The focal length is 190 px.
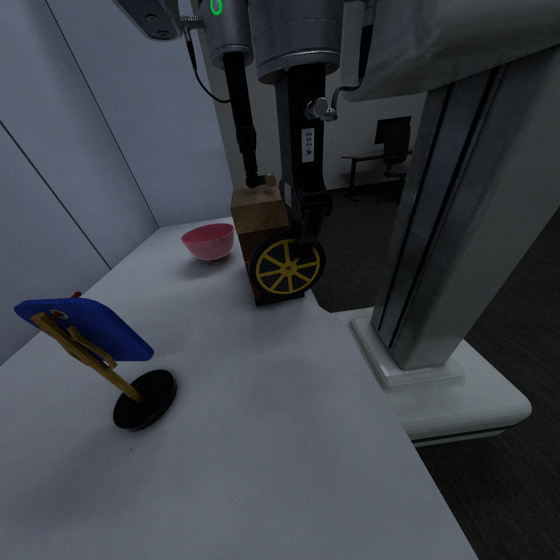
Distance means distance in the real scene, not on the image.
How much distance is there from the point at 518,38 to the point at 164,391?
0.57 m

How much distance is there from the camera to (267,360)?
0.28m

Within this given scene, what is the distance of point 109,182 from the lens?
0.67 metres

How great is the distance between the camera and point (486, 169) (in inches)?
11.76

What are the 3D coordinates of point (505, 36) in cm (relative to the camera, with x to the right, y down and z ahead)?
(23.3, -25.2, 19.2)

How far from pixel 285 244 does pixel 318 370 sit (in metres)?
0.18

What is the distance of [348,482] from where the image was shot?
0.558 feet

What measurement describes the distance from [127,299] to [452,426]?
94.9 centimetres

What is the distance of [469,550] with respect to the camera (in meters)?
0.14

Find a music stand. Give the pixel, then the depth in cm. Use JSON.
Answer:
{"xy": [148, 390], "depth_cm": 24.3}

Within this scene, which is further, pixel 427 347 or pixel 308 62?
pixel 427 347

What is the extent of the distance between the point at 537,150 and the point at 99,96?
3.900ft

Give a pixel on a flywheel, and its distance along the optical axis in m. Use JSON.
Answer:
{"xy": [260, 269], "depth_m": 0.220}

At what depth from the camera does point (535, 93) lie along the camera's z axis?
0.24 m

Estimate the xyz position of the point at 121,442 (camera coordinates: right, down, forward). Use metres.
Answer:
(-0.183, 0.187, 0.214)

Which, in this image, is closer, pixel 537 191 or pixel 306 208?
pixel 306 208

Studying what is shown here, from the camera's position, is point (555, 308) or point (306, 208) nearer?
point (306, 208)

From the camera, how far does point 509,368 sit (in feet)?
2.98

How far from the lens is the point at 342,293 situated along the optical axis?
1.49 metres

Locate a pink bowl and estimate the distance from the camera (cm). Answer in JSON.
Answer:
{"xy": [216, 246], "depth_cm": 49.2}
